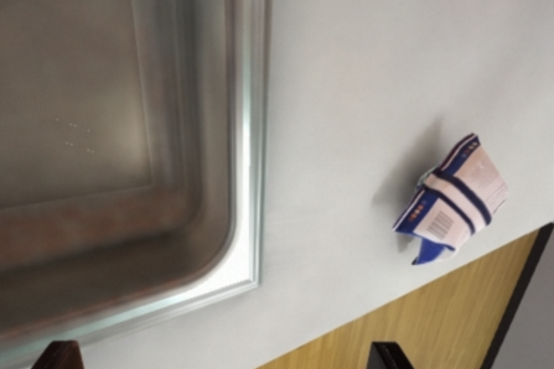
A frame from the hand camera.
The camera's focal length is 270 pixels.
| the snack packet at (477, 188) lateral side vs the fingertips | right |
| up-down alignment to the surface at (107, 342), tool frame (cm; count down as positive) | 10.8 |
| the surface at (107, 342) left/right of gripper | left |
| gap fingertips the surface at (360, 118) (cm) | 22.6 |
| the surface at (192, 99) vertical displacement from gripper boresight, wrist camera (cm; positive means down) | -6.9 |
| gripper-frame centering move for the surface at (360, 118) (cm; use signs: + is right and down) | (11.8, -5.2) |
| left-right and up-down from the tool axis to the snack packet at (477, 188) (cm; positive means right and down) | (24.8, 1.9) |
